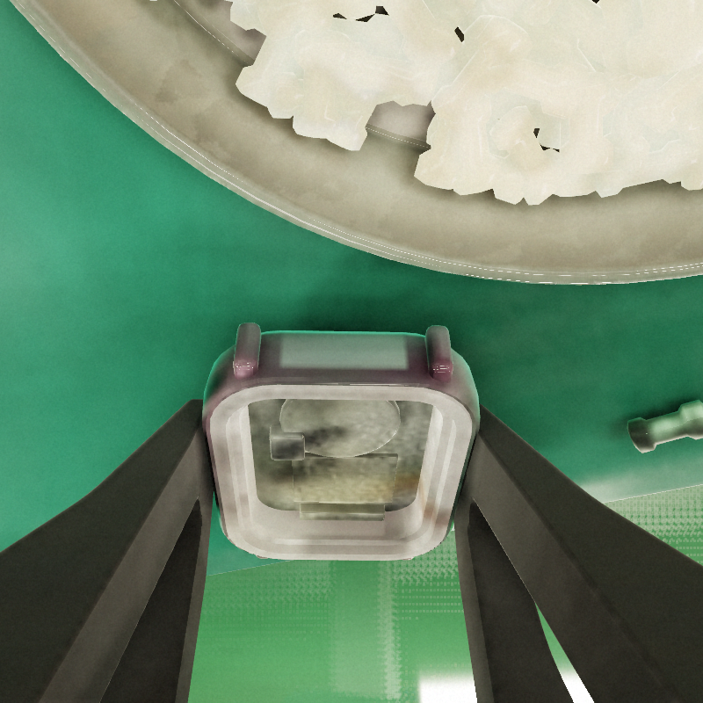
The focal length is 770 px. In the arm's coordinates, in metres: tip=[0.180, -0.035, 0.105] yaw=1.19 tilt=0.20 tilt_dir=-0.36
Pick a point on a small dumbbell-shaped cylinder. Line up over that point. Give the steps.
Small dumbbell-shaped cylinder: pixel (677, 423)
Spot straight below the gripper: (333, 384)
Gap right in the picture: about 0.056 m
Gap up in the picture: about -0.003 m
Picture right, in the arm's axes = (cos(yaw), sin(yaw)) = (cos(1.19), sin(1.19)) = (0.372, 0.928)
Picture up, in the arm's axes = (-sin(yaw), cos(yaw)) = (-0.928, 0.372)
Move = gap right * picture right + gap up * picture up = 0.056 * (0.372, 0.928) + (-0.003) * (-0.928, 0.372) = (0.024, 0.051) m
Goal = tip + move = (0.180, -0.035) + (0.024, 0.051) = (0.204, 0.016) m
Length of the move = sqrt(0.024^2 + 0.051^2) = 0.056 m
Already lined up (within 0.02 m)? 0.056 >= 0.02, so no
